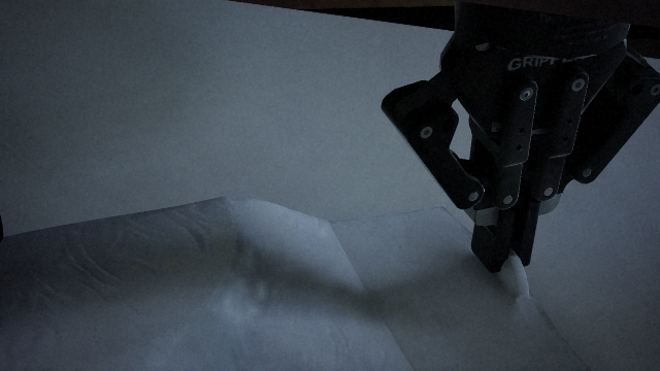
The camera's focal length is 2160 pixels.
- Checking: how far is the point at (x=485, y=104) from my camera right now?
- about 35.6 inches
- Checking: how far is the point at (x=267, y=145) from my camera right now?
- about 43.2 inches
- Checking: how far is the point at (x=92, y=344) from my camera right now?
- about 34.4 inches
